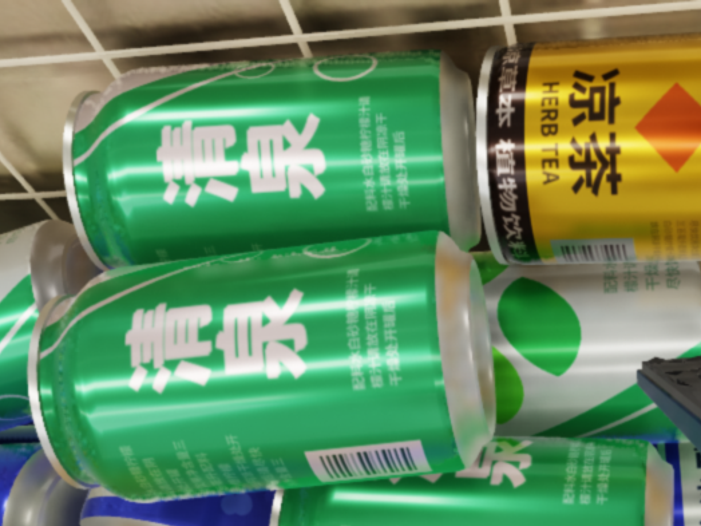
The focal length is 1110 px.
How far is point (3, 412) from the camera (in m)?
0.380
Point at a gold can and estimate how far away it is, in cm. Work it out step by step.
Pixel: (573, 192)
Opposite edges: (615, 37), (620, 262)
Apparent span = sqrt((620 - 615)^2 + (262 - 37)^2) = 225 px
True span ≈ 6.3 cm
Distance = focal length * true span / apparent span = 1110 * 6.3 / 225 = 31.1 cm
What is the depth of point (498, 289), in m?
0.339
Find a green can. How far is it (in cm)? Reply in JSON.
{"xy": [541, 506], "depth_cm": 30.5}
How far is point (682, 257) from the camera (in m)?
0.321
